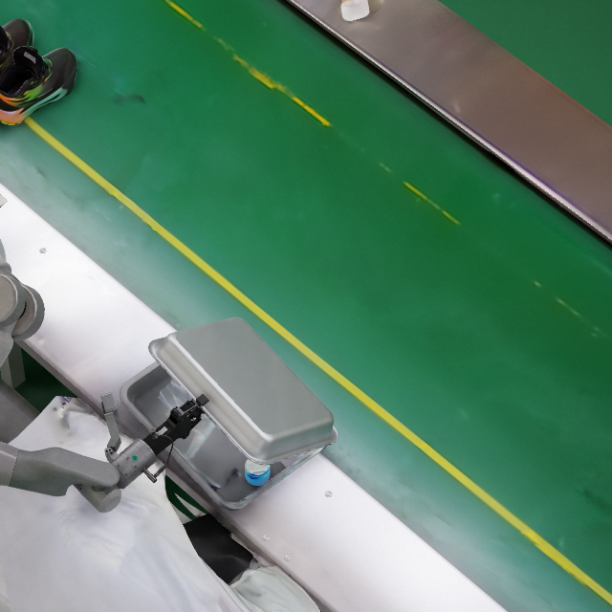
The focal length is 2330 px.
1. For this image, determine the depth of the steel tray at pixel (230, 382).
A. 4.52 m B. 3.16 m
A.
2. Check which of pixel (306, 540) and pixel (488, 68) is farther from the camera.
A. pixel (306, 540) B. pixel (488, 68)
B.
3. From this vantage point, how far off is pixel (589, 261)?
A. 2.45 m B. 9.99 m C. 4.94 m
C.
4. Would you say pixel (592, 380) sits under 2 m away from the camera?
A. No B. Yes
A.
